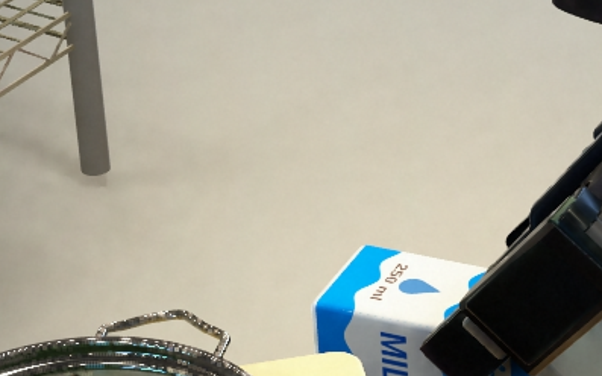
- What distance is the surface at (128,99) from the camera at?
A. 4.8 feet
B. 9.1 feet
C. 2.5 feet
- B.
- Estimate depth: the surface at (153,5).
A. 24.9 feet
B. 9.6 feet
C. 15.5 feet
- B.
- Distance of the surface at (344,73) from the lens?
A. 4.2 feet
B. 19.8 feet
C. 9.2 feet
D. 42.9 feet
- C.
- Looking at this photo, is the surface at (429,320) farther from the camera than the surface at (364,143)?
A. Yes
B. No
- B.
